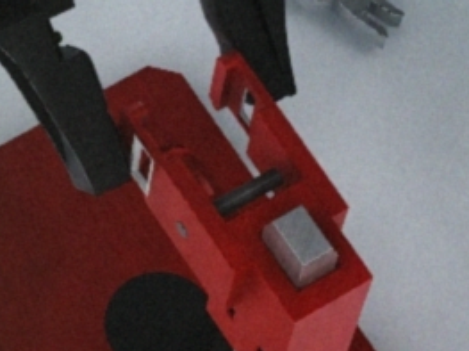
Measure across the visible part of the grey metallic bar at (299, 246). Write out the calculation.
Physical size ≈ 2.2 cm
Edges: (279, 217), (320, 276)
Apparent size = √((320 - 279)² + (276 - 217)²) = 72 px
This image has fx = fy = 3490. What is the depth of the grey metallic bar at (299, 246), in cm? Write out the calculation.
Distance from the camera = focal length × physical size / apparent size = 3490 × 2.2 / 72 = 106.6 cm
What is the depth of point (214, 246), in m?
1.055
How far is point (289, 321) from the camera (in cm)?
105.0
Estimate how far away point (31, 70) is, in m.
1.057
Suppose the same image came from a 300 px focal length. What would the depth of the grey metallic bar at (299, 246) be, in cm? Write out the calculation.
Distance from the camera = focal length × physical size / apparent size = 300 × 2.2 / 72 = 9.2 cm
